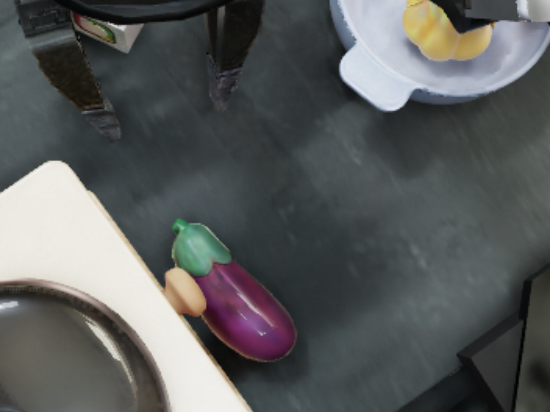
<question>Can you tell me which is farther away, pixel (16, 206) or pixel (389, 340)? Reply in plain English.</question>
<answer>When pixel (16, 206) and pixel (389, 340) are compared by camera distance, the farther is pixel (389, 340).</answer>
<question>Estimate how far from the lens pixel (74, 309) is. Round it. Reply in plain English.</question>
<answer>The range from the camera to pixel (74, 309) is 25 centimetres.</answer>
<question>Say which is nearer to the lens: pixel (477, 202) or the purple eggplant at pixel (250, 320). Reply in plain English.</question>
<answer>In the depth comparison of pixel (477, 202) and the purple eggplant at pixel (250, 320), the closer one is the purple eggplant at pixel (250, 320).</answer>
